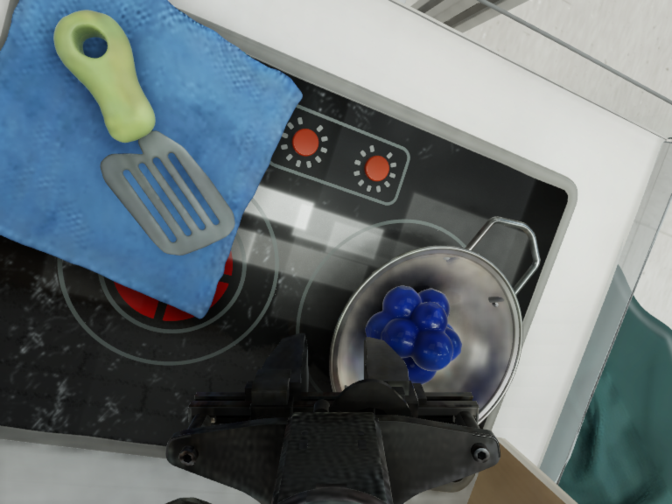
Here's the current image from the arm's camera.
Looking through the camera, the spot at (8, 311) is about 0.185m away.
Looking through the camera, the spot at (393, 494) is about 0.141m away.
Looking through the camera, the spot at (549, 94) is about 0.243m away.
Looking through the camera, the spot at (485, 491) is about 0.268m away.
Looking through the camera, the spot at (496, 314) is about 0.230m away.
Looking through the camera, the spot at (134, 19) is about 0.171m away.
